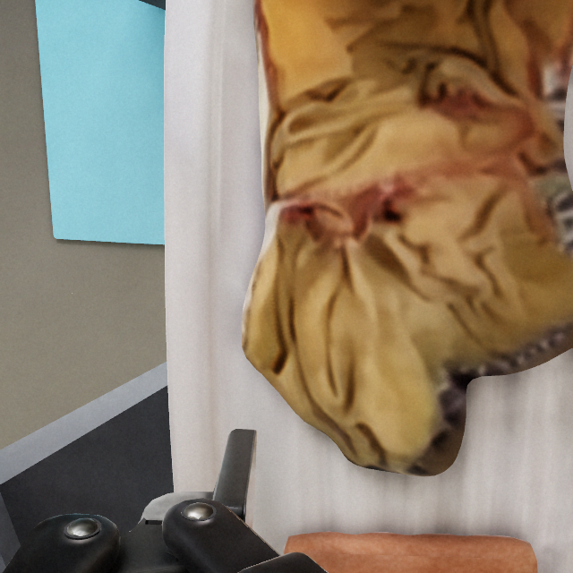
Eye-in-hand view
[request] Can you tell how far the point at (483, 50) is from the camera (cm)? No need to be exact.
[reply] 21
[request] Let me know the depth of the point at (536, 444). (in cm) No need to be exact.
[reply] 26
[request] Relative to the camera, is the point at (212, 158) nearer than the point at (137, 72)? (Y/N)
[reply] Y
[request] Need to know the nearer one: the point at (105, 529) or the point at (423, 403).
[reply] point at (105, 529)
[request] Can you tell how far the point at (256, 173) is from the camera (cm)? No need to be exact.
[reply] 24
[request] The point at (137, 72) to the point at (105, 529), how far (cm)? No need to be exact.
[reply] 109
